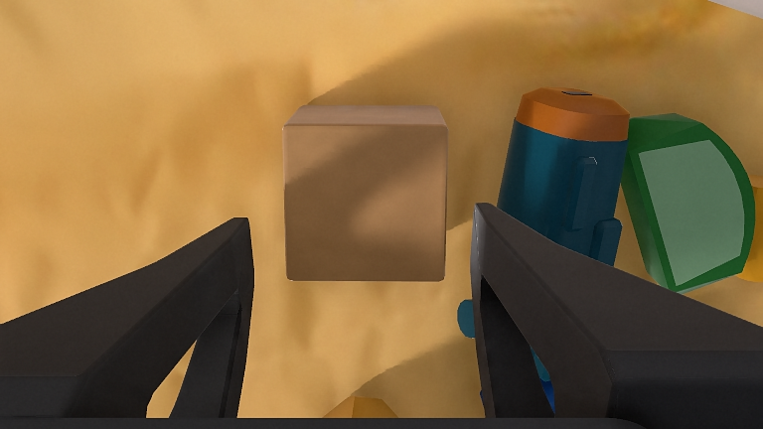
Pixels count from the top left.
Prompt: Sideways, where's the surface at (x=487, y=98) compared to the fingertips, in centimeters?
Response: right: 2.6 centimetres

Prompt: Which direction and how far sideways to align the fingertips with the brown wooden cube, in centimeters?
Response: left: 0.4 centimetres

Prompt: Give the horizontal offset in the image from the fingertips to the green arch brick seen at (x=677, y=243). (Unit: centimeters)
Response: right: 6.4 centimetres

Prompt: How far would my fingertips travel in a straight line to get to the surface at (x=410, y=134), in centimeters?
Response: approximately 2.1 centimetres

Prompt: What's the remaining forward stroke to the brown wooden cube, in centimeters?
Response: approximately 0.7 centimetres

Prompt: How far forward is the green arch brick seen at (x=677, y=243), measured from the fingertips along where the gripper points, in centimeters?
Response: approximately 1.5 centimetres

Prompt: how far to the surface at (x=153, y=19) from the fingertips
(Unit: centimeters)
Response: approximately 6.8 centimetres

